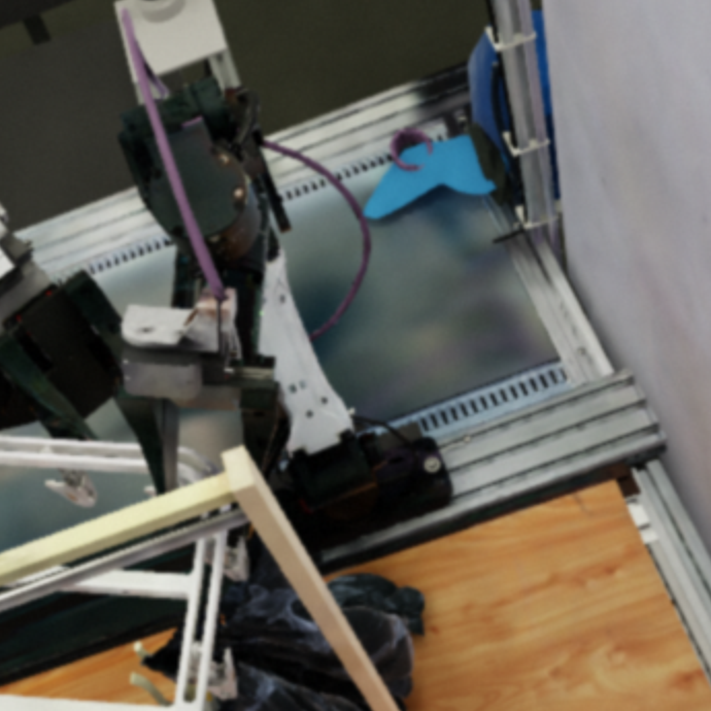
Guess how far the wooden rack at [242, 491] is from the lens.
24.1 inches.

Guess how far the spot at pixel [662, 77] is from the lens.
33.7 inches.

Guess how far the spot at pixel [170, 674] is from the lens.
36.0 inches.

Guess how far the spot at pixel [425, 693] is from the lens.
45.5 inches.

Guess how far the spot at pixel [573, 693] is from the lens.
44.4 inches.

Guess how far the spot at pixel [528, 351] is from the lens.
52.4 inches.

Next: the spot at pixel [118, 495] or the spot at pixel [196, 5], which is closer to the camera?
The spot at pixel [118, 495].

